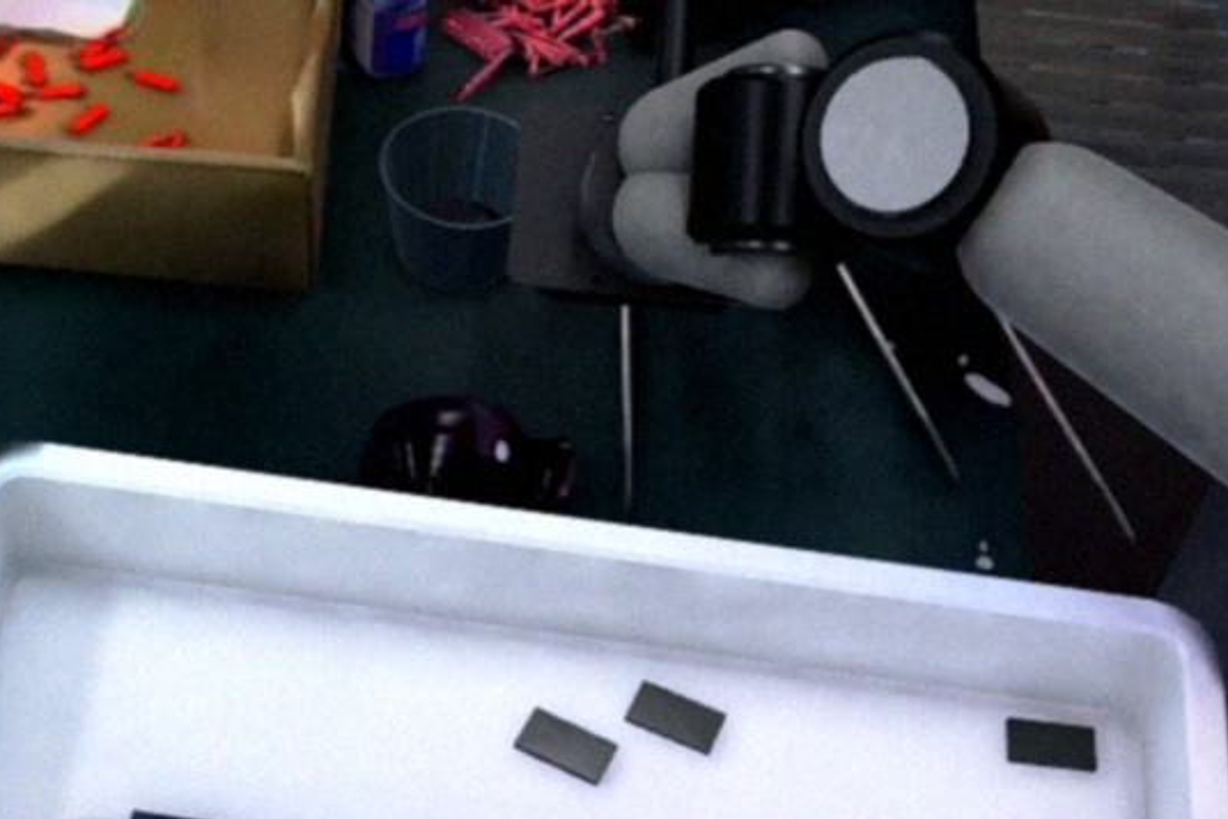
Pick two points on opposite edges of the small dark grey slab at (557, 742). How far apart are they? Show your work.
True size ≈ 2.8 cm
Edges: (523, 726), (607, 766)
Apparent size = √((607 − 523)² + (766 − 726)²) = 93 px
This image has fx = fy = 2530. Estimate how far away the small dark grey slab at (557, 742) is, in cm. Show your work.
Distance from the camera = focal length × true size / apparent size = 2530 × 2.8 / 93 = 76.2 cm
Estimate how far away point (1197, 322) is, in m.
0.682
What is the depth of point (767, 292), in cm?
78.1
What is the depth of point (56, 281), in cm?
97.5
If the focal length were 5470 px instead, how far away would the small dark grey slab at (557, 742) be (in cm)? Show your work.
Distance from the camera = focal length × true size / apparent size = 5470 × 2.8 / 93 = 164.7 cm
